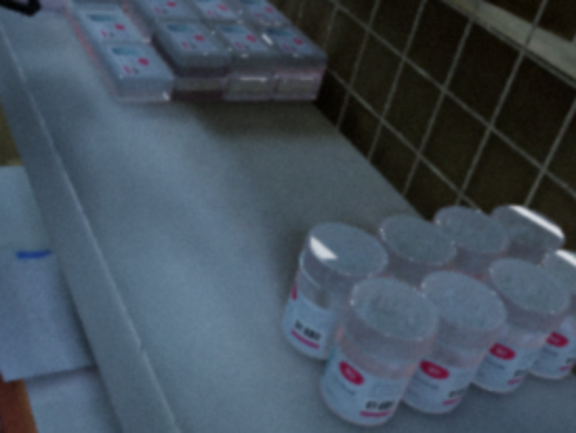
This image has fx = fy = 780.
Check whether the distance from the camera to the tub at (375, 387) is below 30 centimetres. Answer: nope
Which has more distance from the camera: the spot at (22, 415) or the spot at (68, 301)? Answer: the spot at (68, 301)
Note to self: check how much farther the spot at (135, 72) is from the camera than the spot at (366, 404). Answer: 26.3 centimetres
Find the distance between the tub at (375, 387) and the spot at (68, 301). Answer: 54.1 centimetres
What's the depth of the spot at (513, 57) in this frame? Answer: 63.1 centimetres
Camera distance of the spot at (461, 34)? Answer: 67.8 centimetres
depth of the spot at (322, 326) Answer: 49.7 centimetres
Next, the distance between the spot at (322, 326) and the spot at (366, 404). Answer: 5.6 centimetres
